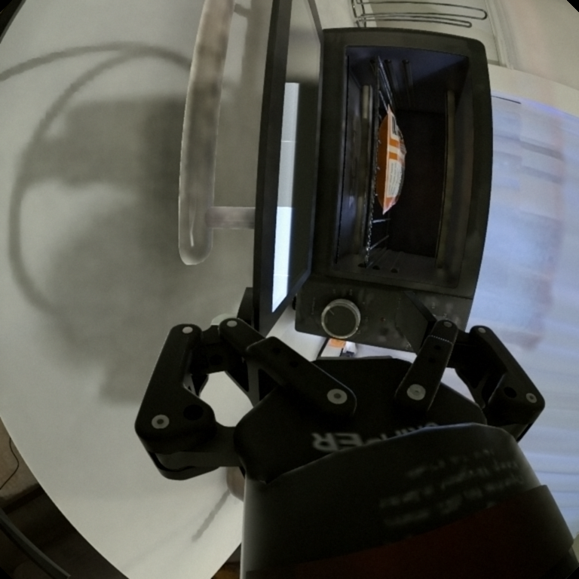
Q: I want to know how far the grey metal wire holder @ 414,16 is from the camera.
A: It's 30 centimeters away.
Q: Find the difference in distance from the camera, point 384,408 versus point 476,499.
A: 5 centimeters more distance.
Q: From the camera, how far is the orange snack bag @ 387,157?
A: About 25 centimeters from the camera.
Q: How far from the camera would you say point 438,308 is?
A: 26 centimeters.
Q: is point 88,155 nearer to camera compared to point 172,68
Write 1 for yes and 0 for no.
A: 1
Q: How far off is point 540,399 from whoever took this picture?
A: Depth: 7 centimeters.
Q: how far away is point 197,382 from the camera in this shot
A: Point 197,382 sits about 11 centimeters away.
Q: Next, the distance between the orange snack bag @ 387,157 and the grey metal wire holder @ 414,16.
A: Just about 40 centimeters.
